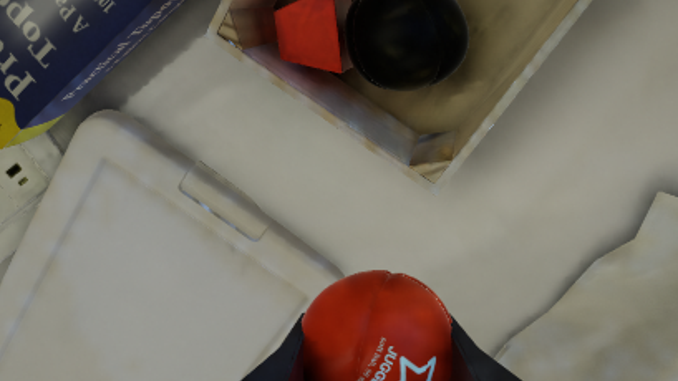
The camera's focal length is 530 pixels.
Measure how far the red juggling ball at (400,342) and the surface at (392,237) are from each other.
17.0 cm
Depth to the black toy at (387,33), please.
23.9 cm
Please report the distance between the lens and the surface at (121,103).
34.6 cm
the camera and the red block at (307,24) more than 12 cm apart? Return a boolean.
true
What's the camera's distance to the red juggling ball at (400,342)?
16.6 cm
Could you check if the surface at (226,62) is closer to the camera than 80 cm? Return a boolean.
true
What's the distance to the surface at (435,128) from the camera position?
30.0 cm
